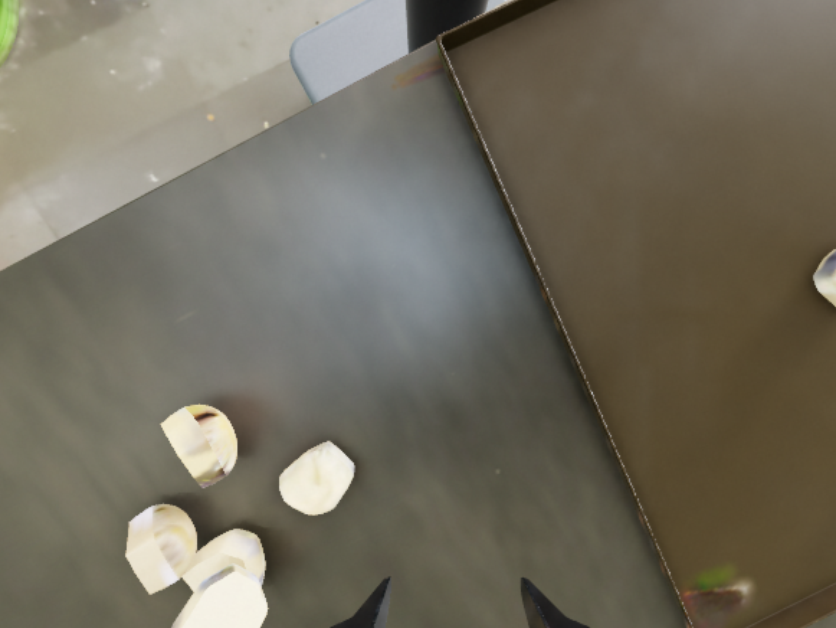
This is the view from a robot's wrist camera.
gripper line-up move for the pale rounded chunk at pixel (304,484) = left by 0.084 m, then up by 0.015 m
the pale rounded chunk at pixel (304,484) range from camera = 0.191 m
